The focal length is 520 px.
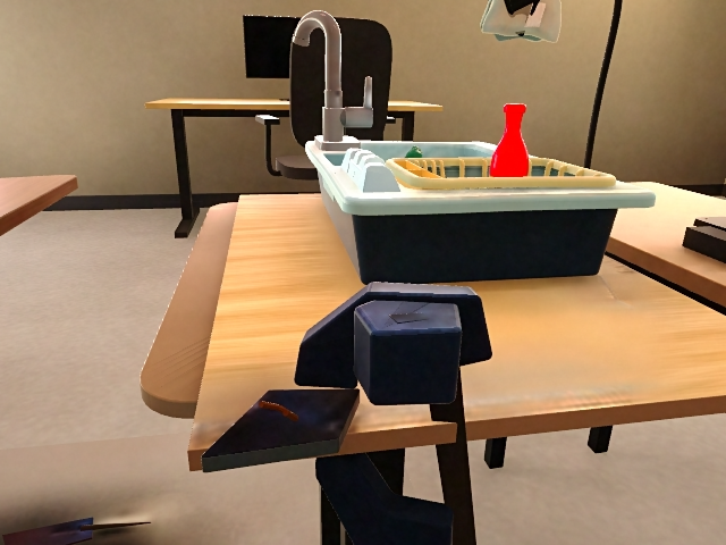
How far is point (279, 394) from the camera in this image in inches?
10.91

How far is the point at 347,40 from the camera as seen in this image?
2.221m

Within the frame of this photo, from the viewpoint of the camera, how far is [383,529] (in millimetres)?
288

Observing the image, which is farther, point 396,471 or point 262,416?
point 396,471

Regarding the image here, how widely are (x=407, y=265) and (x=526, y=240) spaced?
0.106 m

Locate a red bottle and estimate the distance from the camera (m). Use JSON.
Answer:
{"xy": [505, 164], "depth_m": 0.447}

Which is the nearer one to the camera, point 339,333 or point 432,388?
point 432,388

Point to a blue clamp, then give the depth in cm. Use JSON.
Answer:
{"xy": [389, 334], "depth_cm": 21.6}

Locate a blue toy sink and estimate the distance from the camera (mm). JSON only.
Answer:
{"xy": [550, 235], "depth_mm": 453}

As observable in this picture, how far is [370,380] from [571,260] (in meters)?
0.312

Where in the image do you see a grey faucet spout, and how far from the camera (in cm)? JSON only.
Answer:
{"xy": [327, 24], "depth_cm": 61.5}

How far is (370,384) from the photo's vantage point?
22.5 cm

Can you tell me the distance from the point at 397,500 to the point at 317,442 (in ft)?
0.270

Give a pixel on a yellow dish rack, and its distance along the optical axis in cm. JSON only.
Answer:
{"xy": [408, 167], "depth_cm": 52.1}

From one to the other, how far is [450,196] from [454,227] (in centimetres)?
3.6

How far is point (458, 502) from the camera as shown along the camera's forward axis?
289 mm

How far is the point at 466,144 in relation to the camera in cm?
76.1

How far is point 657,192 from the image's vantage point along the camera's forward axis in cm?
102.4

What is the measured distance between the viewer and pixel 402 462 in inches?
20.58

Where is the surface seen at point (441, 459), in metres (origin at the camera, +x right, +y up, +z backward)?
(0.042, -0.100, -0.280)

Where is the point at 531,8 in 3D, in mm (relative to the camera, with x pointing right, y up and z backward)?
(156, 245, -484)

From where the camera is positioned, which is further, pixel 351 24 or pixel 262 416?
pixel 351 24
